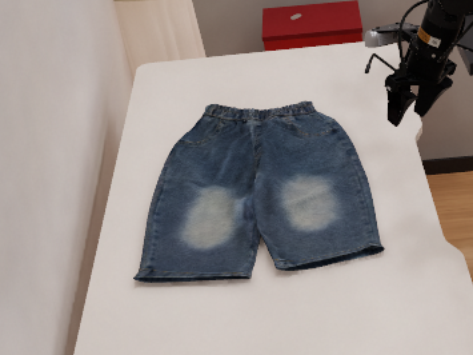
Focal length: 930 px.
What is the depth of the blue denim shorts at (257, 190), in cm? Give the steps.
Physical size ≈ 39.0 cm
Opposite edges: (153, 195), (368, 185)
Apparent size = √((368 − 153)² + (195 − 185)²) = 215 px
Distance from the camera = focal length × physical size ÷ apparent size = 930 × 39.0 ÷ 215 = 168.7 cm
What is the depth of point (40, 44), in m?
1.573
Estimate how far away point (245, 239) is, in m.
1.579
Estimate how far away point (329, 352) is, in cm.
135.0
